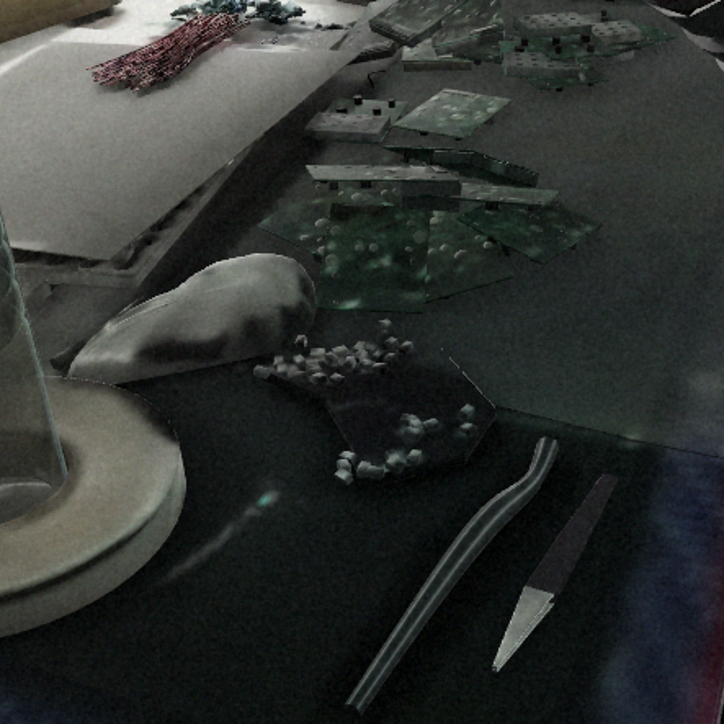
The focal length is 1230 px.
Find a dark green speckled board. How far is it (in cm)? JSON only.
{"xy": [373, 255], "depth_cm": 66.6}
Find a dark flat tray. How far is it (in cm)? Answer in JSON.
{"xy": [412, 396], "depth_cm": 57.6}
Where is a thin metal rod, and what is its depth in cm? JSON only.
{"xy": [476, 538], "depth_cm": 48.7}
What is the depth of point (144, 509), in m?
0.494
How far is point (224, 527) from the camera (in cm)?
51.2
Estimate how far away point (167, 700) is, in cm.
43.4
